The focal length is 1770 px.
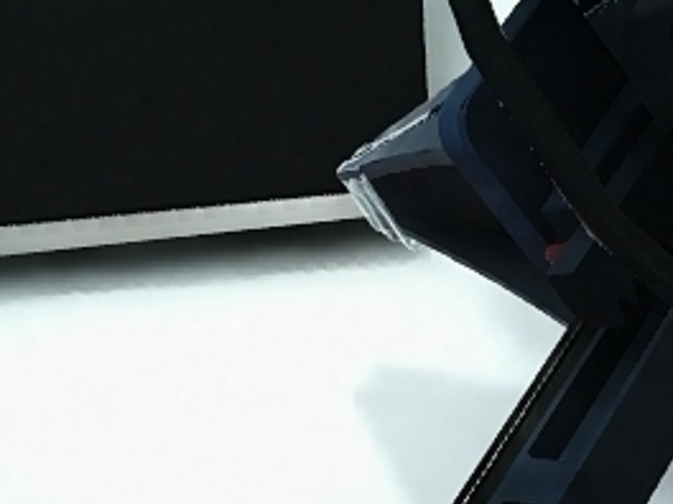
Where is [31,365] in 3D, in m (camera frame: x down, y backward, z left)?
(0.021, -0.332, 0.057)

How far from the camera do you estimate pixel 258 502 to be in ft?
0.99

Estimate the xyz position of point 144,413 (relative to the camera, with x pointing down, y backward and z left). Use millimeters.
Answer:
(29, -320, 35)

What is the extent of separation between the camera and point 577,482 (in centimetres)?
18.8

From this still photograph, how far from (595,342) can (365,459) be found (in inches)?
4.22

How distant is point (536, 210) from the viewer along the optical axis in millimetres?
218

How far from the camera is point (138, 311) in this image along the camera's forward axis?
0.34 meters

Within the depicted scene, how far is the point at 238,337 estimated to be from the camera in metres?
0.33

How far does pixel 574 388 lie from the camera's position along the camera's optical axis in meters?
0.20

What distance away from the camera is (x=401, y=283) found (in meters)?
0.33

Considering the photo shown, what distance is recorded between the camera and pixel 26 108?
1.178ft

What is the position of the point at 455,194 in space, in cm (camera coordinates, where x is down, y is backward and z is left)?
(-0.9, -27.8, -1.8)

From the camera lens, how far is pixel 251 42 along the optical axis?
0.36m
